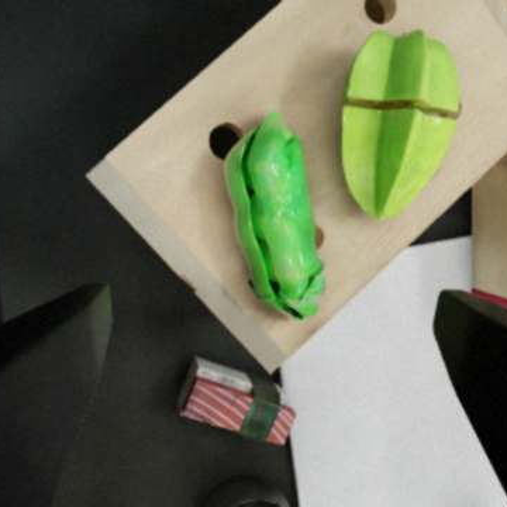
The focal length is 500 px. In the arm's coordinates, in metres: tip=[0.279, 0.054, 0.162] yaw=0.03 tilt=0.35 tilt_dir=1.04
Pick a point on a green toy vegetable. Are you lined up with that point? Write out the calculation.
Green toy vegetable: at (283, 251)
Where the gripper would land: (201, 252)
Gap right in the picture ≈ 0.030 m
Gap up in the picture ≈ 0.003 m
Picture right, in the arm's axes = (cos(yaw), sin(yaw)) = (cos(0.03), sin(0.03)) = (1.000, 0.030)
Picture up, in the arm's axes = (-sin(yaw), cos(yaw)) = (-0.030, 1.000)
Move = gap right * picture right + gap up * picture up = 0.030 * (1.000, 0.030) + 0.003 * (-0.030, 1.000) = (0.030, 0.004) m
New position = tip + move = (0.279, 0.054) + (0.030, 0.004) = (0.309, 0.058) m
Distance to move = sqrt(0.030^2 + 0.004^2) = 0.030 m
Lined up (within 0.02 m)? 0.030 >= 0.02, so no
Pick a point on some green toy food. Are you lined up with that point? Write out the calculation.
Green toy food: at (397, 161)
Where the gripper would land: (201, 252)
Gap right in the picture ≈ 0.072 m
Gap up in the picture ≈ 0.040 m
Picture right, in the arm's axes = (cos(yaw), sin(yaw)) = (cos(0.03), sin(0.03)) = (1.000, 0.030)
Picture up, in the arm's axes = (-sin(yaw), cos(yaw)) = (-0.030, 1.000)
Move = gap right * picture right + gap up * picture up = 0.072 * (1.000, 0.030) + 0.040 * (-0.030, 1.000) = (0.071, 0.042) m
New position = tip + move = (0.279, 0.054) + (0.071, 0.042) = (0.350, 0.096) m
Distance to move = sqrt(0.071^2 + 0.042^2) = 0.082 m
Lined up (within 0.02 m)? 0.082 >= 0.02, so no
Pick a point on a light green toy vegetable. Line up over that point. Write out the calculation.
Light green toy vegetable: at (395, 76)
Where the gripper would land: (201, 252)
Gap right in the picture ≈ 0.071 m
Gap up in the picture ≈ 0.073 m
Picture right, in the arm's axes = (cos(yaw), sin(yaw)) = (cos(0.03), sin(0.03)) = (1.000, 0.030)
Picture up, in the arm's axes = (-sin(yaw), cos(yaw)) = (-0.030, 1.000)
Move = gap right * picture right + gap up * picture up = 0.071 * (1.000, 0.030) + 0.073 * (-0.030, 1.000) = (0.069, 0.075) m
New position = tip + move = (0.279, 0.054) + (0.069, 0.075) = (0.348, 0.129) m
Distance to move = sqrt(0.069^2 + 0.075^2) = 0.102 m
Already lined up (within 0.02 m)? 0.102 >= 0.02, so no
